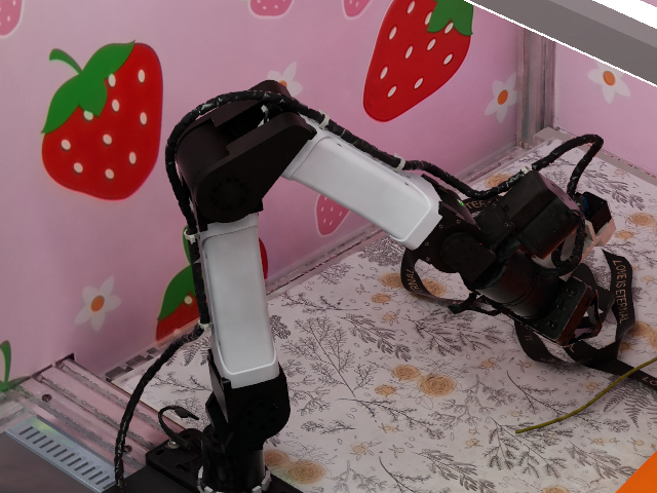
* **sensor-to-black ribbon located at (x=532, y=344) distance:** 320 centimeters.
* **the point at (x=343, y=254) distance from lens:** 336 centimeters.
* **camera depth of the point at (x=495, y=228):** 287 centimeters.
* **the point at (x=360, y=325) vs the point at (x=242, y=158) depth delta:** 53 centimeters.
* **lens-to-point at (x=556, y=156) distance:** 290 centimeters.
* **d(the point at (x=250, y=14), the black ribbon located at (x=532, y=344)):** 47 centimeters.
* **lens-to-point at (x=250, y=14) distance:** 319 centimeters.
